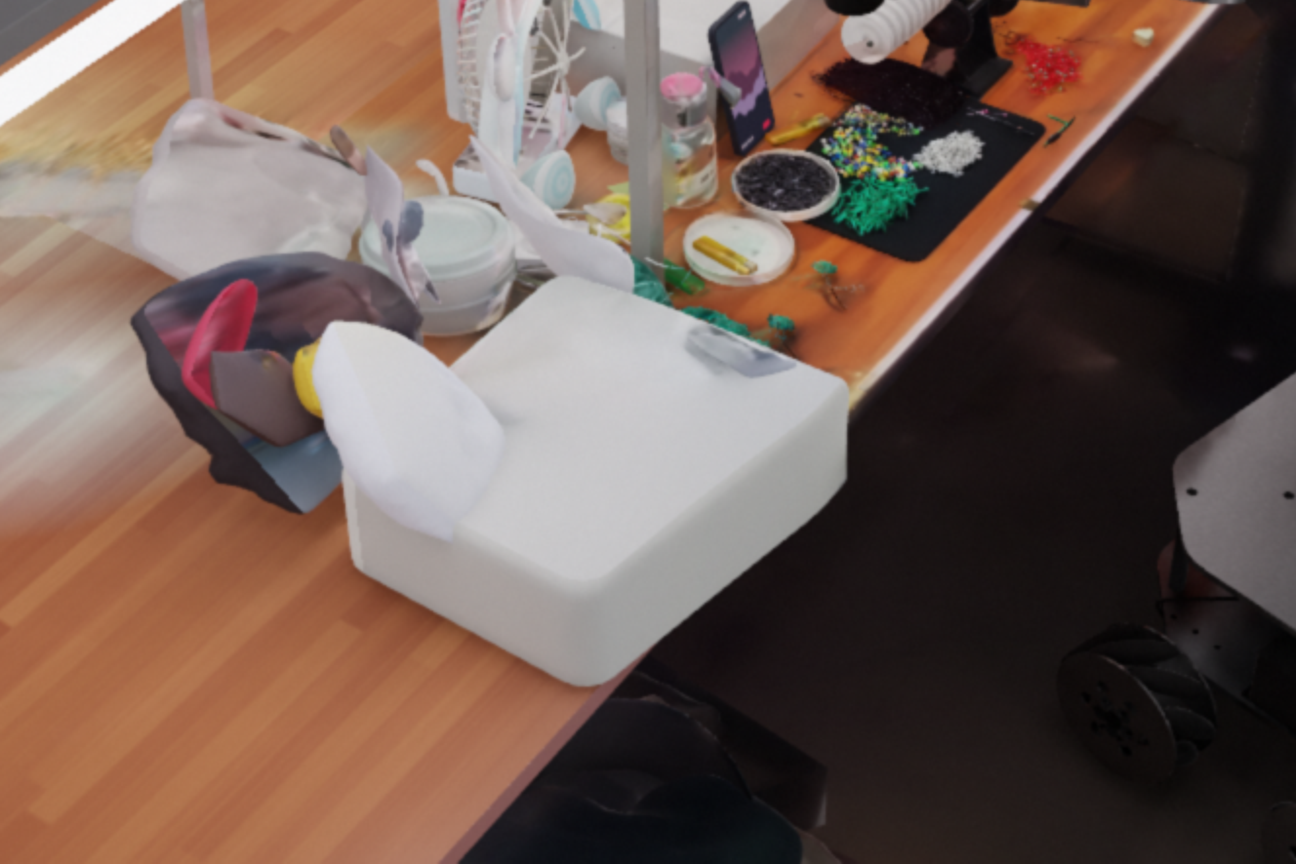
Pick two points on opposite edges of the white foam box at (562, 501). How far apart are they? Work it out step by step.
Real size ≈ 38.9 cm
Opposite edges: (437, 613), (746, 339)
Size in pixels = √((746 - 437)² + (613 - 339)²) = 413 px
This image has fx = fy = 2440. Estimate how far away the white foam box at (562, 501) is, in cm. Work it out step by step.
Depth = focal length · real size / size in pixels = 2440 · 38.9 / 413 = 229.8 cm
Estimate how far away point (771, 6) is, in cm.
275.7
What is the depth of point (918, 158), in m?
2.694
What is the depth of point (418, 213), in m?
2.329
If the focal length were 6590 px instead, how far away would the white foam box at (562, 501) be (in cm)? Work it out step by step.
Depth = focal length · real size / size in pixels = 6590 · 38.9 / 413 = 620.7 cm
